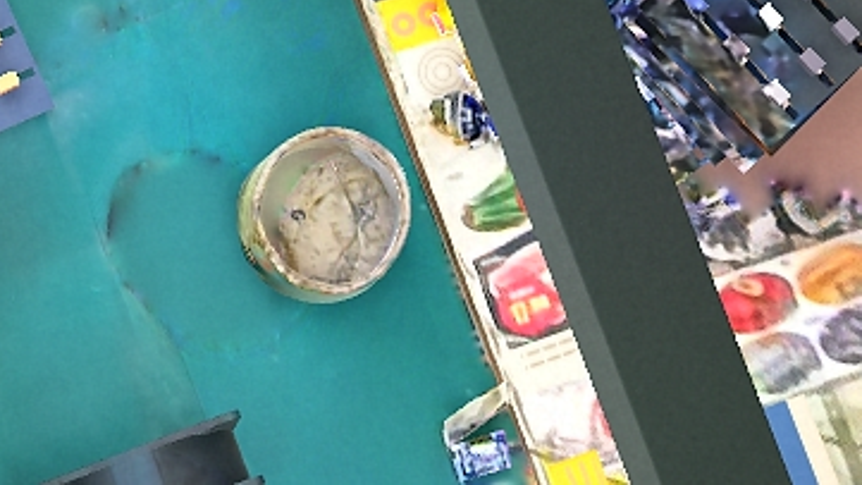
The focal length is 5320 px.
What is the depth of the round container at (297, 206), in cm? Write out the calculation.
Actual span ~ 9.5 cm
Edge pixels: (260, 279), (388, 150)
Span in the image = sqrt((388 - 260)**2 + (279 - 150)**2) = 182 px
Distance = focal length * actual span / span in the image = 5320 * 9.5 / 182 = 277.7 cm
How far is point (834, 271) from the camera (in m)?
2.74
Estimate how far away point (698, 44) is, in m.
2.66
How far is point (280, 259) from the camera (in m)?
2.70
